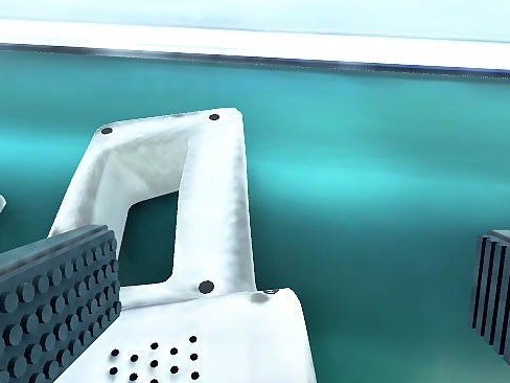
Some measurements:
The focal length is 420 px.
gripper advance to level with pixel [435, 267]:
4.0 inches.
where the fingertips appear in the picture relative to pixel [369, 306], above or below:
Above.
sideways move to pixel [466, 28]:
6.3 inches to the right.
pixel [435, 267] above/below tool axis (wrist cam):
1.2 inches down.
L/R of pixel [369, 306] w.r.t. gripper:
Right.
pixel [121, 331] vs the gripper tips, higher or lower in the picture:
Lower.
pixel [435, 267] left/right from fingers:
2.9 inches to the right.
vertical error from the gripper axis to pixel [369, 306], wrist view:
1.8 inches down.
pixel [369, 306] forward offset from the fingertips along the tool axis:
3.3 inches.
